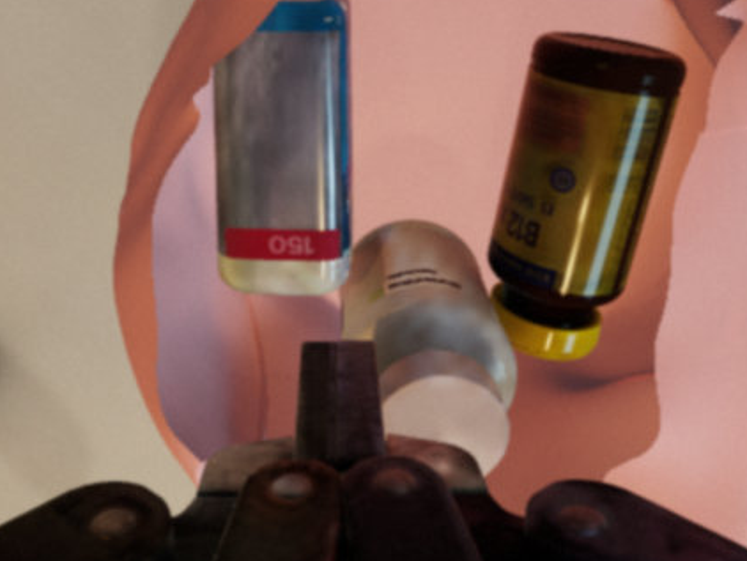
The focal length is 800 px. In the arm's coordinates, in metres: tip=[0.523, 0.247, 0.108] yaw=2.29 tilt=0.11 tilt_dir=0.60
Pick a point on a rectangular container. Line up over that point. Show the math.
Rectangular container: pixel (294, 114)
Spot straight below the gripper: (333, 180)
Offset right in the picture ≈ -0.011 m
Offset up in the picture ≈ 0.021 m
Picture right, in the arm's axes = (cos(yaw), sin(yaw)) = (cos(2.29), sin(2.29)) = (-0.659, 0.752)
Picture up, in the arm's axes = (-sin(yaw), cos(yaw)) = (-0.752, -0.659)
Move = offset right × picture right + offset up × picture up = -0.011 × (-0.659, 0.752) + 0.021 × (-0.752, -0.659) = (-0.009, -0.022) m
Target = tip + move = (0.523, 0.247) + (-0.009, -0.022) = (0.514, 0.225) m
Distance to move = √((-0.009)² + (-0.022)²) = 0.024 m
Lined up before the move (within 0.02 m)? 0.024 ≥ 0.02, so no
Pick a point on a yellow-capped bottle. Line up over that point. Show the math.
Yellow-capped bottle: pixel (560, 215)
Spot straight below the gripper: (333, 180)
Offset right in the picture ≈ 0.073 m
Offset up in the picture ≈ -0.016 m
Picture right, in the arm's axes = (cos(yaw), sin(yaw)) = (cos(2.29), sin(2.29)) = (-0.659, 0.752)
Picture up, in the arm's axes = (-sin(yaw), cos(yaw)) = (-0.752, -0.659)
Move = offset right × picture right + offset up × picture up = 0.073 × (-0.659, 0.752) + (-0.016) × (-0.752, -0.659) = (-0.036, 0.065) m
Target = tip + move = (0.523, 0.247) + (-0.036, 0.065) = (0.487, 0.312) m
Distance to move = √((-0.036)² + 0.065²) = 0.074 m
Lined up before the move (within 0.02 m)? 0.074 ≥ 0.02, so no
